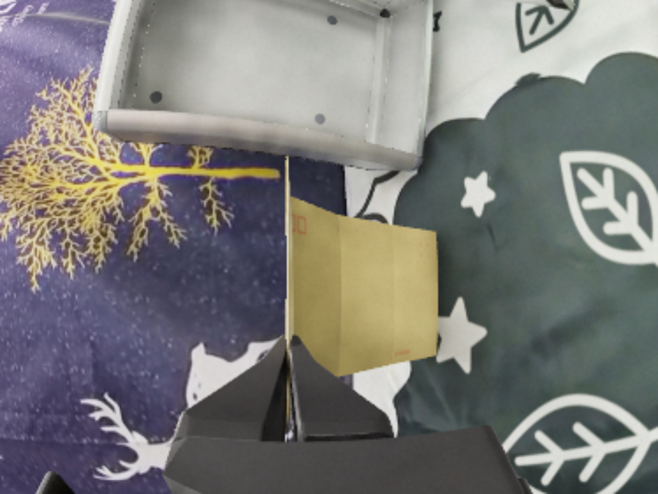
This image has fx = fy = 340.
Of the two, the brown paper envelope at (375,296) and the spot at (324,72), the farther is the spot at (324,72).
The distance separating the spot at (314,109) and the brown paper envelope at (375,296) is roughly 21.3 cm.
Between the spot at (551,266) and the spot at (363,382), the greater distance from the camera belongs to the spot at (363,382).
The spot at (187,278) and the spot at (194,236) are 5.1 cm apart.
